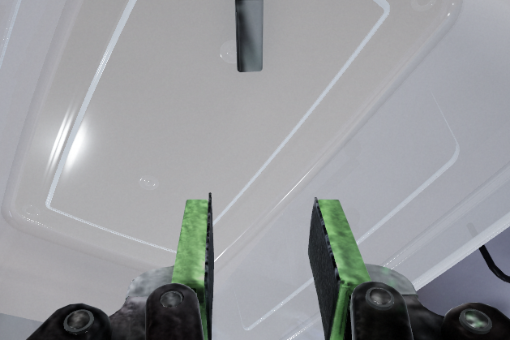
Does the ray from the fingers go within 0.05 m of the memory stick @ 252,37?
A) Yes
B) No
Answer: A
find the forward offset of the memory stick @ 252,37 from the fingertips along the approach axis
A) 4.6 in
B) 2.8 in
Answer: A
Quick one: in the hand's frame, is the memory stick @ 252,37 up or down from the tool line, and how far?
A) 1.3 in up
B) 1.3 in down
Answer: A
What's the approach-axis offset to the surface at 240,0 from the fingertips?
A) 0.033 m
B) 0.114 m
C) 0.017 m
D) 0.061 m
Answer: B
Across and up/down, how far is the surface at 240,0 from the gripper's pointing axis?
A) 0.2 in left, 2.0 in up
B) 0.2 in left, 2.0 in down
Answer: A
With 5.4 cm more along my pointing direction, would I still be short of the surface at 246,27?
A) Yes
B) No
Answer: A
